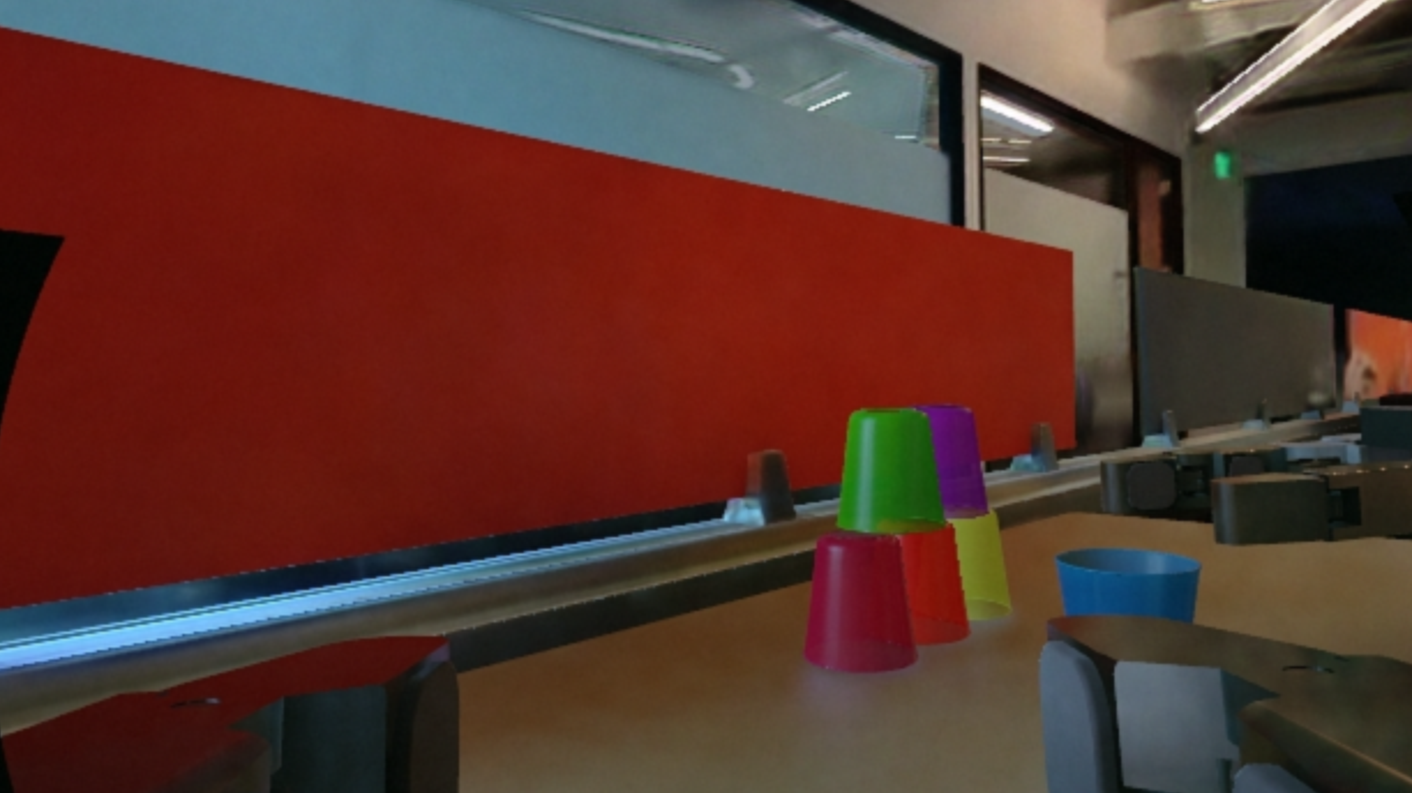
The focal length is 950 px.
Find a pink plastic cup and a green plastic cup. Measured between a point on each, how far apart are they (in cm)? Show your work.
Pink plastic cup: pixel (873, 605), depth ≈ 62.4 cm
Green plastic cup: pixel (891, 480), depth ≈ 65.6 cm
Difference in the image plane ≈ 8.0 cm
Depth difference = 65.6 - 62.4 = 3.2 cm
Total distance = sqrt(difference in the image plane^2 + depth difference^2) = sqrt(8.0^2 + 3.2^2) = 8.6 cm
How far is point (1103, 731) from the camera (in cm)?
12.2
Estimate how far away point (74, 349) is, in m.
0.526
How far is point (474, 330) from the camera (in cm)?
71.2
